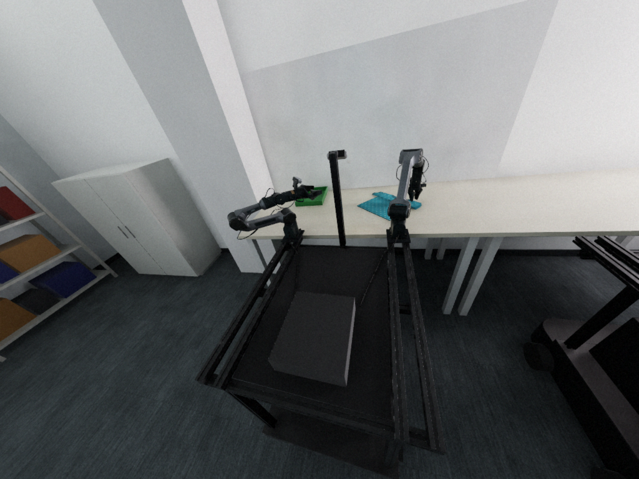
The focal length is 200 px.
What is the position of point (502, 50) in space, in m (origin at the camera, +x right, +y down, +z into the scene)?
(1.005, -1.039, 1.075)

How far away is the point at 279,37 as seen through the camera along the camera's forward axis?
1.224 m

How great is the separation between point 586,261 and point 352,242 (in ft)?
6.281

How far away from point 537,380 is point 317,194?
1571 mm

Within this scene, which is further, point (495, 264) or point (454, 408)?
point (495, 264)

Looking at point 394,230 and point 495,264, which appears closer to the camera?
point 394,230

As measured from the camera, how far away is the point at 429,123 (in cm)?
133.0

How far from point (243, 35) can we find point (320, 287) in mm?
1645

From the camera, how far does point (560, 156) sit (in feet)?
4.258

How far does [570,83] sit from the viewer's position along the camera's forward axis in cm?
109.9

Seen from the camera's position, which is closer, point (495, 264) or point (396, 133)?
point (396, 133)

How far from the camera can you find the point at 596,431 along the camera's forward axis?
32.28 inches

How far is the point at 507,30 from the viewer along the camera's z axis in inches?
40.62

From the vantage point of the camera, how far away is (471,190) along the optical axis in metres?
1.349

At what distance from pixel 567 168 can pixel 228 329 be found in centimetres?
226.4

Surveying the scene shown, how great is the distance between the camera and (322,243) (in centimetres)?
215.6

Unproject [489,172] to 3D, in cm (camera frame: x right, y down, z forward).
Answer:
(124.5, -49.1, 143.5)

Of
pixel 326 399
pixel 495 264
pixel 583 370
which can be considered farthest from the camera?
pixel 495 264

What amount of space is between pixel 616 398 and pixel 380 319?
105.9 cm

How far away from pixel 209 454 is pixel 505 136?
2581mm

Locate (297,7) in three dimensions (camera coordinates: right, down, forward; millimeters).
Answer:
(-128, -1342, 1135)

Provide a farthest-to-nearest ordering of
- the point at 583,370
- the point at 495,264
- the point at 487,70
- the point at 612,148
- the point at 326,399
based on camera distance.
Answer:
the point at 495,264 → the point at 612,148 → the point at 487,70 → the point at 583,370 → the point at 326,399

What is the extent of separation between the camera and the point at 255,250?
1.443 m
